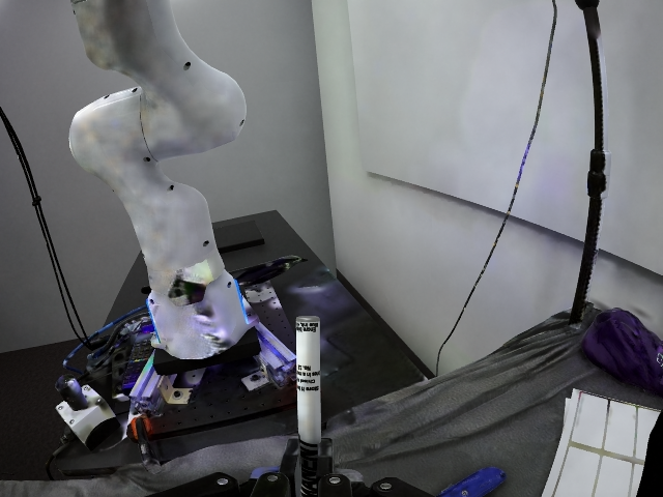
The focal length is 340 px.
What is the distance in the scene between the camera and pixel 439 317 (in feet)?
3.878

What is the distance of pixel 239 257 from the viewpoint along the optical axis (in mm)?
1011

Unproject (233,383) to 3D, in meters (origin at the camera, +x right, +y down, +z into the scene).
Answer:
(-0.153, 0.211, 0.484)

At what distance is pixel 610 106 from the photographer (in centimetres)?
41.3

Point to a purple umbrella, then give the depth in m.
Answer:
(621,346), 0.354 m

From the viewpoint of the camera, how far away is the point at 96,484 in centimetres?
29.8

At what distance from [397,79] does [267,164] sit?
1.094 metres

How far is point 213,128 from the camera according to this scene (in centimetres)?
37.5

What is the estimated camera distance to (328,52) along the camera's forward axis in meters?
1.636

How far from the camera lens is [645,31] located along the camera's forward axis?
0.289m

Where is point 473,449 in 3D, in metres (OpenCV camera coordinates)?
(0.177, 0.250, 0.342)

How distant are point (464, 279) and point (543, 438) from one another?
70.3cm

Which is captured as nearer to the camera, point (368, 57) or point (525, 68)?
point (525, 68)

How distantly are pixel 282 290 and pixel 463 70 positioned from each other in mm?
730

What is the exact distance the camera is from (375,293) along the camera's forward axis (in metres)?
1.746

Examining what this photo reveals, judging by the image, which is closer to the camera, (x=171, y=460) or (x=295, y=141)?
(x=171, y=460)

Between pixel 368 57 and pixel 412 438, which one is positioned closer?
pixel 412 438

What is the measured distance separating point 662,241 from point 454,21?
2.374 feet
